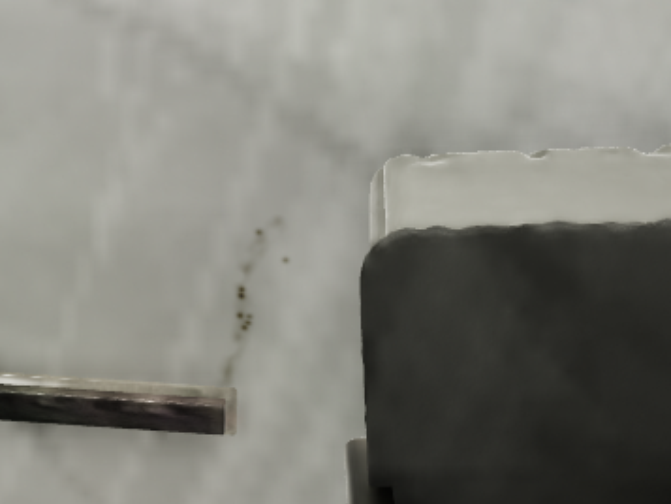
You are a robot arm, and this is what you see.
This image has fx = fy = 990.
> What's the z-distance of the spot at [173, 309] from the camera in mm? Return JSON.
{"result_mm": 202}
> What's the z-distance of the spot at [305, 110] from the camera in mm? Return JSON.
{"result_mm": 182}
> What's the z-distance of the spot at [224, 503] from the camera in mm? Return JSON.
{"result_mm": 225}
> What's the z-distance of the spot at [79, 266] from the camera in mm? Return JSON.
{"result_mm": 199}
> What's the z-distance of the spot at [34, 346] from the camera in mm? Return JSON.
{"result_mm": 208}
